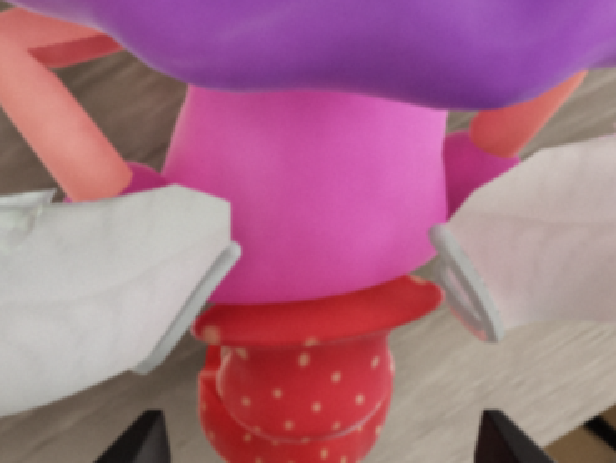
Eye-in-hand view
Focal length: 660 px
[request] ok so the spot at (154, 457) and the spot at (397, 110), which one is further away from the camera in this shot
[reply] the spot at (154, 457)
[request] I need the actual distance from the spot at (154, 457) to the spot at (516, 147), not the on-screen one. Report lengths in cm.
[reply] 7.5 centimetres
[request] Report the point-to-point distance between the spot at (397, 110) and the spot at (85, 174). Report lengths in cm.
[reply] 3.7 centimetres
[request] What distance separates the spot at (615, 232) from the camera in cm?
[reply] 8.0 centimetres
